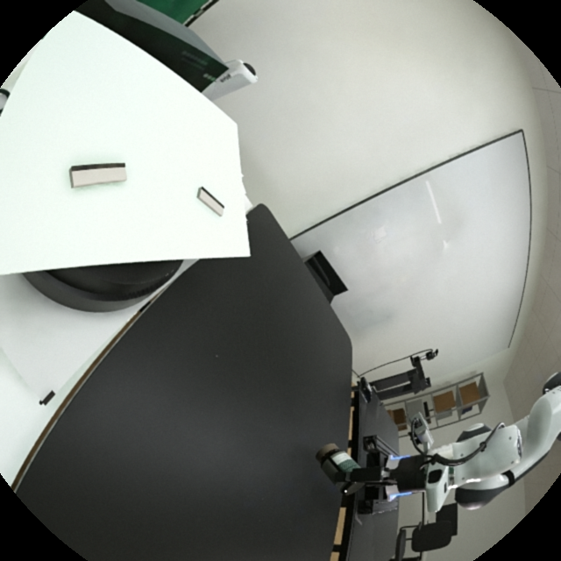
Report the depth value at the supplement bottle at (328, 465).

approximately 36.1 centimeters

Report the depth value at the black cylinder at (89, 281).

approximately 11.7 centimeters

Report the depth value at the white board at (91, 187).

approximately 10.6 centimeters

Report the depth value at the spot at pixel (514, 207).

approximately 104.0 centimeters

